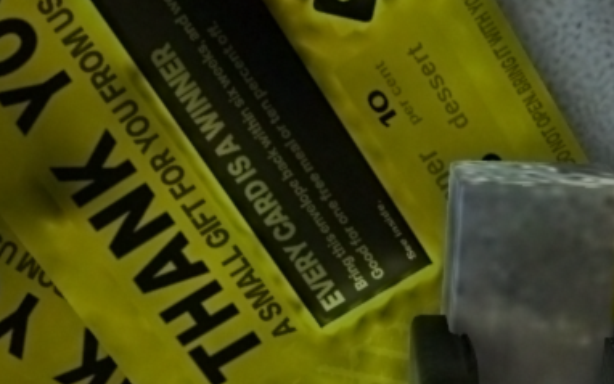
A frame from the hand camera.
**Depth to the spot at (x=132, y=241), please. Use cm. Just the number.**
21.5

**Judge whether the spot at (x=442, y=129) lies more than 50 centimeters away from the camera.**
no

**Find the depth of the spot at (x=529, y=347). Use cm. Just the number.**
15.8

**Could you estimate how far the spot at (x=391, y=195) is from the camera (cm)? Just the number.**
21.0

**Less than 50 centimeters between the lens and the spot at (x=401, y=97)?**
yes

